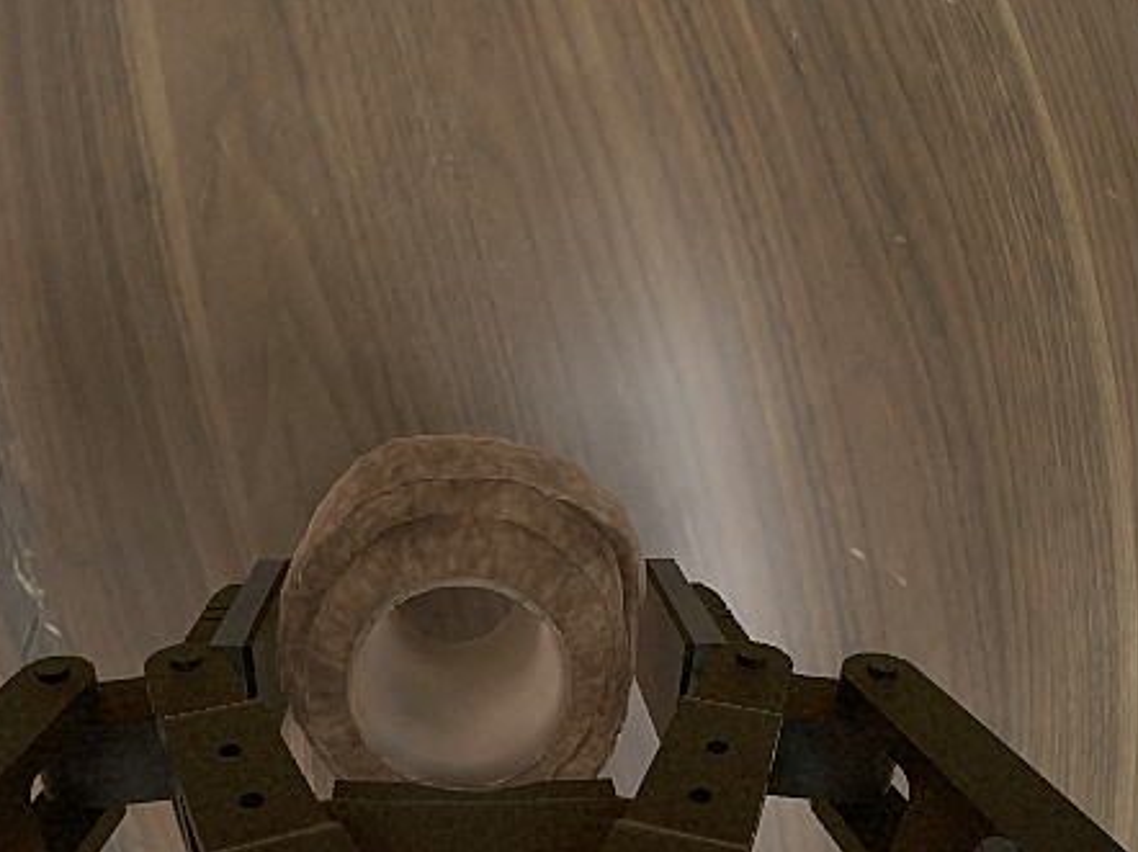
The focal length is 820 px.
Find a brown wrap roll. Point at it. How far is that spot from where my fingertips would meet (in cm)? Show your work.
Where the fingertips would meet: pixel (466, 610), depth ≈ 15.1 cm
Brown wrap roll: pixel (410, 516), depth ≈ 12.2 cm
Ahead = object depth - fingertip depth = 12.2 - 15.1 = -2.9 cm
Right of the fingertips ≈ -0.8 cm
Down from the fingertips ≈ -2.0 cm
Distance = √(ahead² + right² + down²) = √((-2.9)² + (-0.8)² + (-2.0)²) = 3.6 cm
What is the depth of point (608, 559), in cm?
12.4
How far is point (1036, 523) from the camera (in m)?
0.221
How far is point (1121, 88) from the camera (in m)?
0.216
